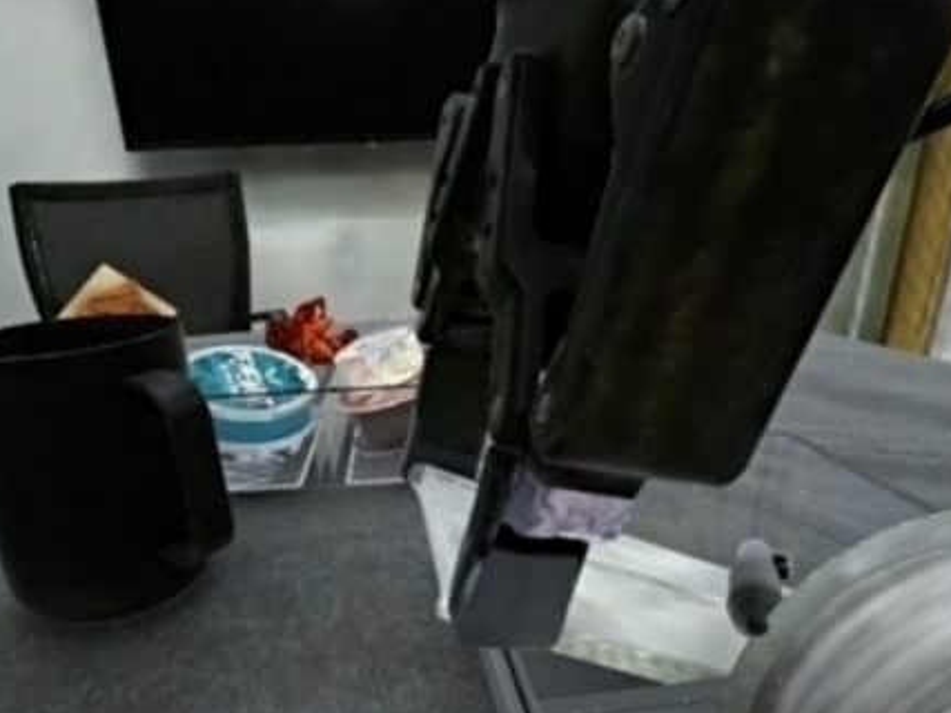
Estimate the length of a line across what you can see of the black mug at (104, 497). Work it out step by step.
Real size: about 12.5 cm
Edge pixels: (48, 320), (141, 614)
Size in pixels = sqrt((141 - 48)^2 + (614 - 320)^2) = 308 px
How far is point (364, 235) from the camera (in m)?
1.902
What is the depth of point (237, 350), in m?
0.379
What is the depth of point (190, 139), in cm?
161.6
